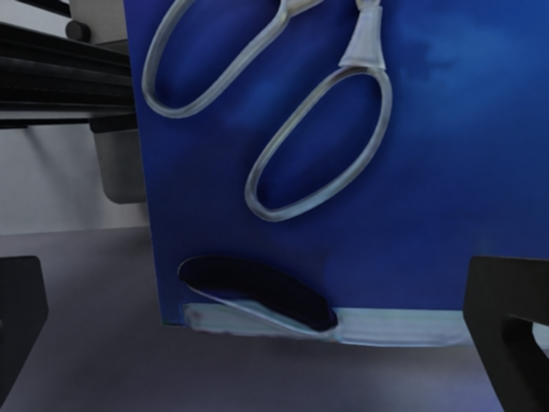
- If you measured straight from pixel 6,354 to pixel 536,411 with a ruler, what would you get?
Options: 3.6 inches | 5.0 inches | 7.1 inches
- 3.6 inches
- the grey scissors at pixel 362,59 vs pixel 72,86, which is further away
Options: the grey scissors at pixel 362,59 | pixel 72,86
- pixel 72,86
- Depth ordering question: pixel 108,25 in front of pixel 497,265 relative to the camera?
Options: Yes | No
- No
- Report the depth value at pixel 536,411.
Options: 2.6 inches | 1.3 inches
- 2.6 inches
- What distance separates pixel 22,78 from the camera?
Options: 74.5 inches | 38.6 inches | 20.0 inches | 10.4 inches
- 20.0 inches
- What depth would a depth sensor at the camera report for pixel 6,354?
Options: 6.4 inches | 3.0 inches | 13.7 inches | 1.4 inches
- 3.0 inches
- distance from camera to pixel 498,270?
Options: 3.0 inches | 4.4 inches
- 3.0 inches
